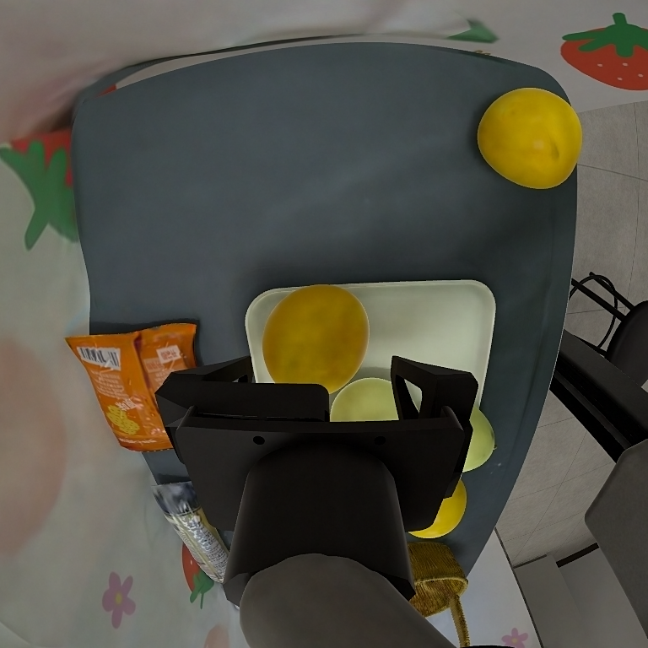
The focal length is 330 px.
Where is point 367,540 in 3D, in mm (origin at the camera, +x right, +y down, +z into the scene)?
(11, 55, 71)

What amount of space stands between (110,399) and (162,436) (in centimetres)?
6.8

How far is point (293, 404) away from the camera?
0.115m

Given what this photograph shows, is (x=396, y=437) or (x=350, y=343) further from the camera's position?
(x=350, y=343)

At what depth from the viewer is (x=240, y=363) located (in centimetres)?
18.0

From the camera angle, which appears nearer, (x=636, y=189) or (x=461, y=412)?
(x=461, y=412)

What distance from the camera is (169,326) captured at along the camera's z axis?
27.0 centimetres

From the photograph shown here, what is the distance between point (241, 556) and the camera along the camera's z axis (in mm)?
69

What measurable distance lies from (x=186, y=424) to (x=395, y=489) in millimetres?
76

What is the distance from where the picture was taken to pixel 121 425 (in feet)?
0.938

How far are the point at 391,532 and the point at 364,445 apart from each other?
3.2cm

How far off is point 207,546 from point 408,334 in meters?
0.395

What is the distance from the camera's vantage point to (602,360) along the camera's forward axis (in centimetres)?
52.9

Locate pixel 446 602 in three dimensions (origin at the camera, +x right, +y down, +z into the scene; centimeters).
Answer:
(22.9, 51.9, 42.8)

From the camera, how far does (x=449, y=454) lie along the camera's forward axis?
106 mm

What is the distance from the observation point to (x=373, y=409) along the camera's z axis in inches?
10.09

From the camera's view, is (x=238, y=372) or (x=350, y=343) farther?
(x=350, y=343)
